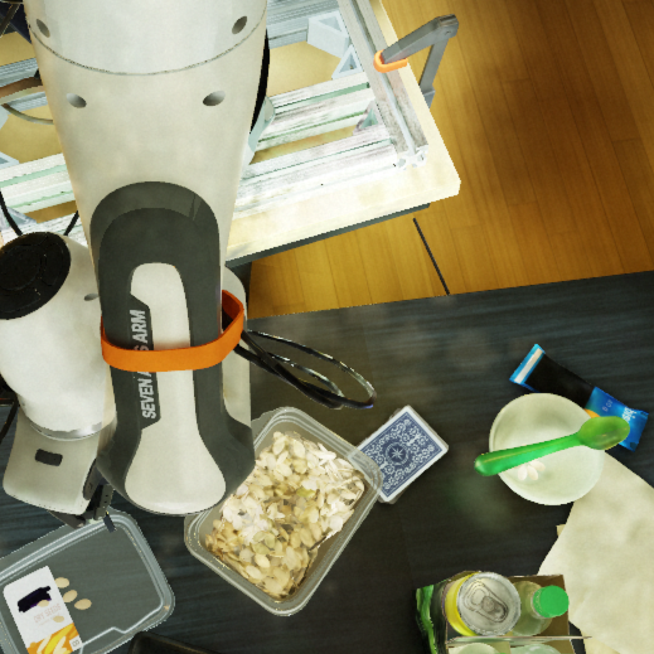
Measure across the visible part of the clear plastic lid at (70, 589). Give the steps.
True span ≈ 13.3 cm
Edge pixels: (42, 535), (104, 653)
Span in pixels = √((104 − 42)² + (653 − 535)²) = 133 px
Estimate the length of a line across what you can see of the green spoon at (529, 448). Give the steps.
True span ≈ 16.0 cm
Edge pixels: (473, 461), (629, 426)
Span in pixels = √((629 − 473)² + (461 − 426)²) = 160 px
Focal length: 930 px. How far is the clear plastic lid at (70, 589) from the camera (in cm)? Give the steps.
Depth = focal length × true span / span in pixels = 930 × 13.3 / 133 = 93.0 cm
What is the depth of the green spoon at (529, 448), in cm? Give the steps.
Depth = focal length × true span / span in pixels = 930 × 16.0 / 160 = 93.0 cm
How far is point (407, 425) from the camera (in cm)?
98.8
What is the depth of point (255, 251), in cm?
104.4
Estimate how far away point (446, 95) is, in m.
2.005
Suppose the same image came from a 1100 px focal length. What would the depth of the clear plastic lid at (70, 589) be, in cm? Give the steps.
Depth = focal length × true span / span in pixels = 1100 × 13.3 / 133 = 110.0 cm
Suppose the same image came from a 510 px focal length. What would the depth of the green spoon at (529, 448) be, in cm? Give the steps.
Depth = focal length × true span / span in pixels = 510 × 16.0 / 160 = 51.0 cm
